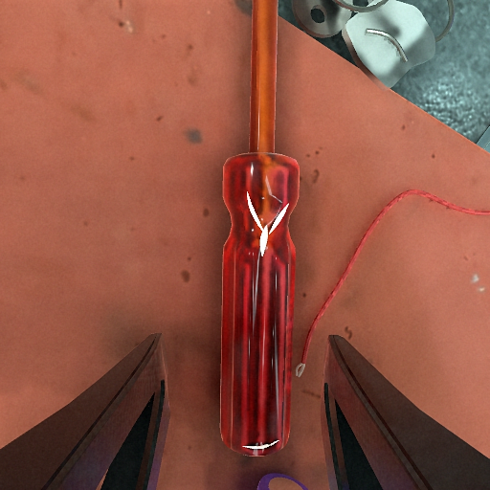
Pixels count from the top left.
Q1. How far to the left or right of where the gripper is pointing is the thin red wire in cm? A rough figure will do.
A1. 8 centimetres right

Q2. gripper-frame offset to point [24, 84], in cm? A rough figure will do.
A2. 6 centimetres left, 6 centimetres up and 3 centimetres forward

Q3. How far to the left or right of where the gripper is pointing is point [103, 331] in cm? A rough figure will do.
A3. 4 centimetres left

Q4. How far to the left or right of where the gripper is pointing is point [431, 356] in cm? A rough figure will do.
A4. 7 centimetres right

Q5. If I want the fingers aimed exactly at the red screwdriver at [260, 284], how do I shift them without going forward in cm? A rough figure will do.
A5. 0 centimetres right and 2 centimetres up

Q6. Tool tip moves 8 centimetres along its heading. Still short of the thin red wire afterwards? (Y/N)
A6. N

